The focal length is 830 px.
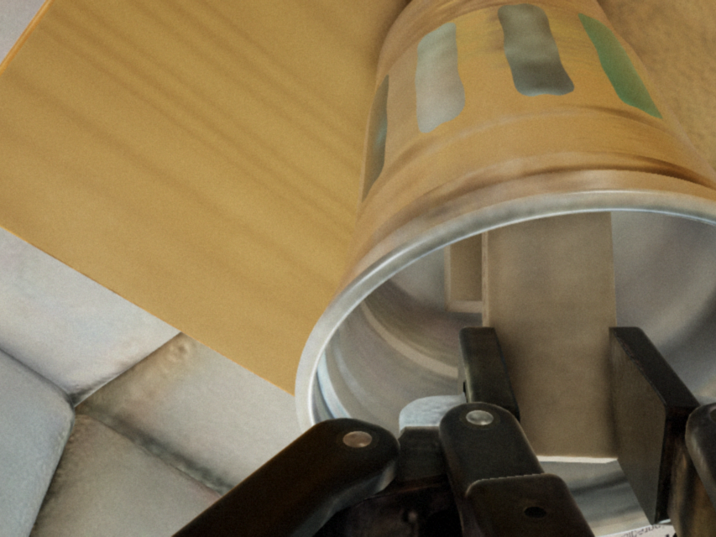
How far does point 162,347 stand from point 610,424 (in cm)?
107.2

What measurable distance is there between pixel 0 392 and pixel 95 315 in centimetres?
15.6

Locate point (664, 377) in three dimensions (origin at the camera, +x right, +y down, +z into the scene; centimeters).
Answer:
(5.2, 1.9, 14.0)

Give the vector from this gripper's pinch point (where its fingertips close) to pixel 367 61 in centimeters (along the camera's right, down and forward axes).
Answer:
(-3.6, -8.1, 7.4)

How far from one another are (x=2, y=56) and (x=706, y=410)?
88.9cm

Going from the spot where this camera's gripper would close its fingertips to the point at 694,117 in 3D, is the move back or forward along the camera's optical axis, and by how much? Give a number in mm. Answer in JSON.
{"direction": "forward", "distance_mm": 85}

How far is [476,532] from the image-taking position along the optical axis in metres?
0.096

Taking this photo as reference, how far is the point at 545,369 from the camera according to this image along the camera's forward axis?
161mm

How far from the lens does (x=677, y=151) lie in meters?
0.148

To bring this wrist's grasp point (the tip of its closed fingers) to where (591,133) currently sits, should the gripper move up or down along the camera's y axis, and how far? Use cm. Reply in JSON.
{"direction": "up", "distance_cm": 4.4}

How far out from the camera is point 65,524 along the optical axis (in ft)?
3.635

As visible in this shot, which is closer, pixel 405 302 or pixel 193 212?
pixel 405 302

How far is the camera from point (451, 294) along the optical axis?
8.09 inches

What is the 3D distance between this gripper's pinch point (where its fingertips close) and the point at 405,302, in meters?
0.053

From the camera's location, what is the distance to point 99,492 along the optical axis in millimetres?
1161

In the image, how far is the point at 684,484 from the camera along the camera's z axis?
12.6cm

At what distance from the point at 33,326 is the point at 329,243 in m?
0.923

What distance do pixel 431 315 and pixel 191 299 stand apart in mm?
123

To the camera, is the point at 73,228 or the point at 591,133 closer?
the point at 591,133

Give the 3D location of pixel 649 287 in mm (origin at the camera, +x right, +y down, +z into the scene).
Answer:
(72, 5, 204)

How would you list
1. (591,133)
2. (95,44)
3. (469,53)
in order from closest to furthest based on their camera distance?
(591,133) → (469,53) → (95,44)

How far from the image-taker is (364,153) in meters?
0.198

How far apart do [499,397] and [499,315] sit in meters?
0.032

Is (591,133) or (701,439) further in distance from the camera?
(591,133)

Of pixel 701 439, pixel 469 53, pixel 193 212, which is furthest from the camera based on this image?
pixel 193 212

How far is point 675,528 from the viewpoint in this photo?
5.11 inches

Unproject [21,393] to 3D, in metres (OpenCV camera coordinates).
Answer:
(-0.451, 0.167, 1.113)
